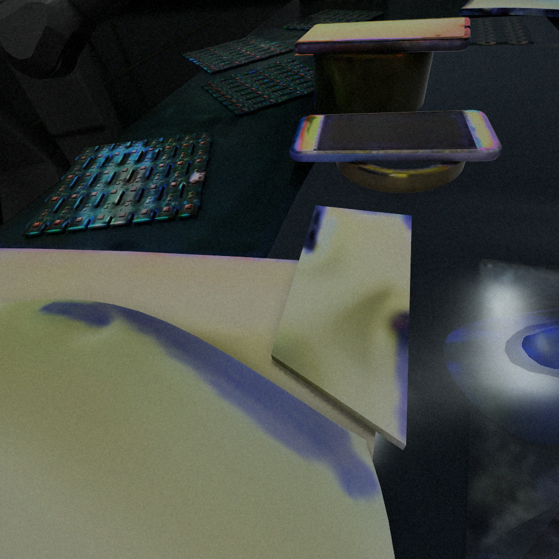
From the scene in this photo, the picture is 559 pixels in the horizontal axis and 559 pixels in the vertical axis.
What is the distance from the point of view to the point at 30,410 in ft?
0.407

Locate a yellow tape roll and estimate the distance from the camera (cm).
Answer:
(367, 175), 23.3 cm

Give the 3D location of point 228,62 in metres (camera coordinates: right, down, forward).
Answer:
(-0.075, -0.317, 0.486)

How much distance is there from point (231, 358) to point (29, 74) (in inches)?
30.37

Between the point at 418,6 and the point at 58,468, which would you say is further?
the point at 418,6

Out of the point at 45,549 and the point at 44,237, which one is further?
the point at 44,237

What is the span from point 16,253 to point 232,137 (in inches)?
8.11

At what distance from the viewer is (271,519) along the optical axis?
0.311 feet

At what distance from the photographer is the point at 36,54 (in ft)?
1.890

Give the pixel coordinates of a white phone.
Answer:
(397, 130)

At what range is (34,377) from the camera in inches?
5.28

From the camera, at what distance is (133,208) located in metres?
0.253

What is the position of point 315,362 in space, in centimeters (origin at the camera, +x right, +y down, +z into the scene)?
(1.6, 3.6, 14.5)

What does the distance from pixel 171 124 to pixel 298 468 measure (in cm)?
36.8

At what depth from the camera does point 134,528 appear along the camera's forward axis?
9.6 centimetres

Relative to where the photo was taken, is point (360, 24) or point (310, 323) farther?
point (360, 24)

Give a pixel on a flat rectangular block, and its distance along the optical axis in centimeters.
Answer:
[317, 332], 15.5 centimeters

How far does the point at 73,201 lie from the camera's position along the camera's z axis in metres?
0.270

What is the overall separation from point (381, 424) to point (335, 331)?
1.74 inches

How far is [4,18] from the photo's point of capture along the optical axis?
547 mm

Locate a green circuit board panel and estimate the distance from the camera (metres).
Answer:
(259,94), 0.387 metres
